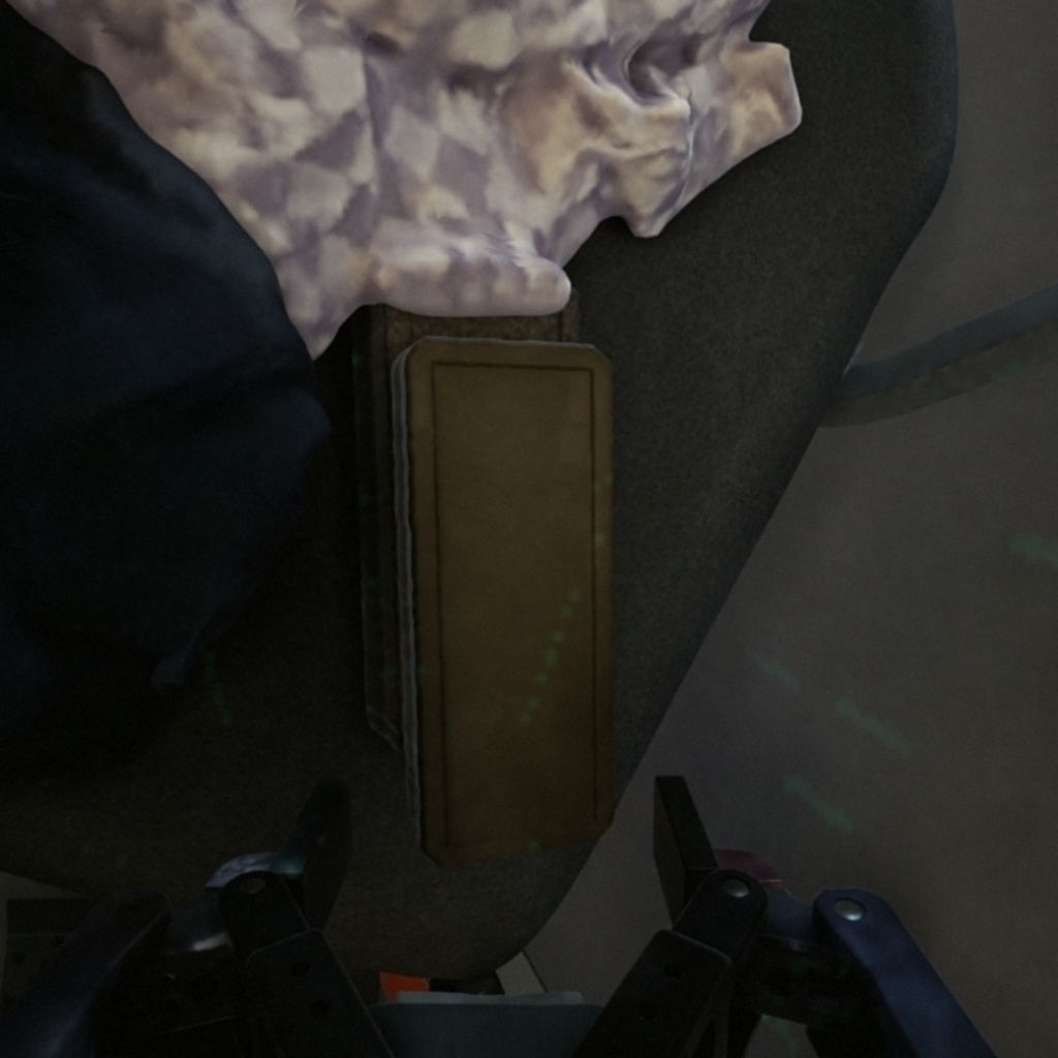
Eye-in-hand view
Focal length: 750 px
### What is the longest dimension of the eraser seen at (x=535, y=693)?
126 millimetres.

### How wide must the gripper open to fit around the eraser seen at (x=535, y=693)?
53 millimetres.

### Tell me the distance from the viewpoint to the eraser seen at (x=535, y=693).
186 millimetres.

